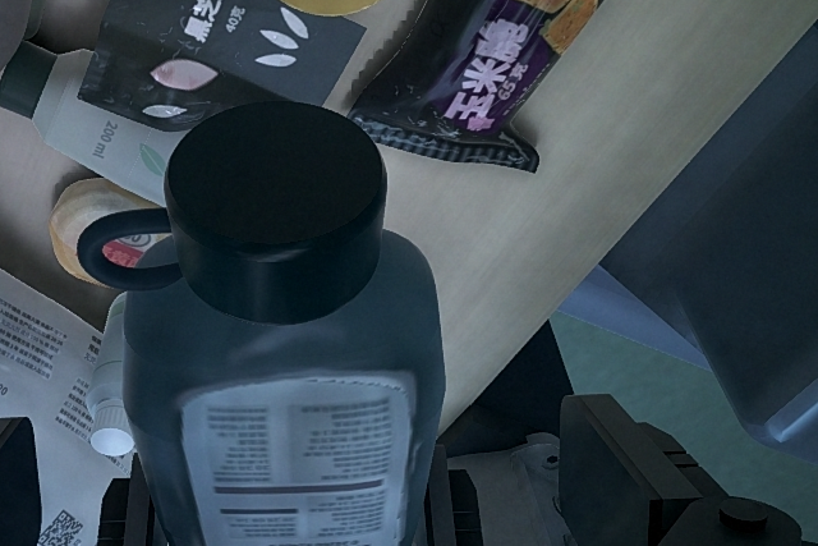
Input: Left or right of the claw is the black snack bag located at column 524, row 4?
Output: Going by the photo, right.
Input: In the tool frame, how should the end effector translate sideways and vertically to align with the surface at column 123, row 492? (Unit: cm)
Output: The sideways and vertical offset from the gripper's axis to the surface at column 123, row 492 is 4.2 centimeters left and 3.8 centimeters down.
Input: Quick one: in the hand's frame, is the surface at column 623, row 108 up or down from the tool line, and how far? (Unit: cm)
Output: The up/down move of the end effector in its own frame that lines it up with the surface at column 623, row 108 is 3.5 centimeters up.
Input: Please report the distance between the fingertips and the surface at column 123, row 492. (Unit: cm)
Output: Something like 8.1 centimeters.
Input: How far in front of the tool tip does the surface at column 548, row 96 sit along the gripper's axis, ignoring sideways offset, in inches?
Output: 12.8 inches more.
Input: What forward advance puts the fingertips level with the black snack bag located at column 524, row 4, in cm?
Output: The black snack bag located at column 524, row 4 is 26.5 centimeters ahead.
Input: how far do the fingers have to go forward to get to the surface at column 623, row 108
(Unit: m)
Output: 0.329 meters from the fingertips.
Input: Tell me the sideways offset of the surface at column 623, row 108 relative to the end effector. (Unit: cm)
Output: Roughly 17.1 centimeters right.
